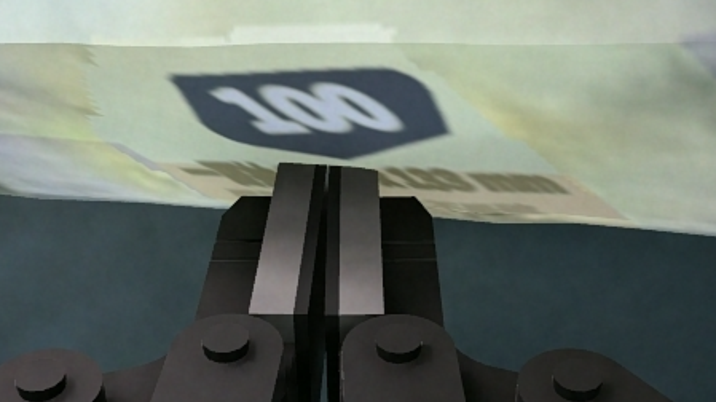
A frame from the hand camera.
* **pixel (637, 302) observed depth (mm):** 229
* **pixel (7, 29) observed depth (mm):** 138
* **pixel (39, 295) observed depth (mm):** 271
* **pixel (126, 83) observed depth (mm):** 143
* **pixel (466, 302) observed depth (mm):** 240
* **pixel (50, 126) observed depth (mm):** 166
